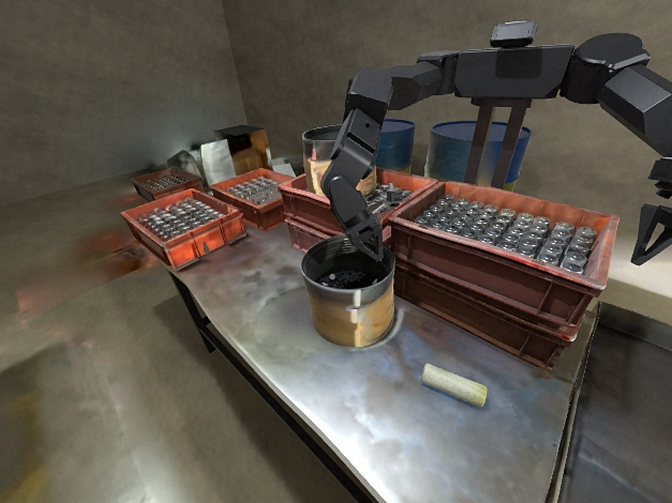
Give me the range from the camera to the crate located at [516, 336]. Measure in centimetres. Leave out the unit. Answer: 60.7
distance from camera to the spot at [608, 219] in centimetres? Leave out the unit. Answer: 63.0
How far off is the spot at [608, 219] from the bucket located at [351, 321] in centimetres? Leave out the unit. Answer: 61.2
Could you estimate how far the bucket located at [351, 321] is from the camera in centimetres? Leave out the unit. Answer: 62.2
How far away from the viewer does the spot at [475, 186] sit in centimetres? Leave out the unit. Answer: 79.6
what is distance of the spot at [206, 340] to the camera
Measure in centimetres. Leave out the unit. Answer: 156.6
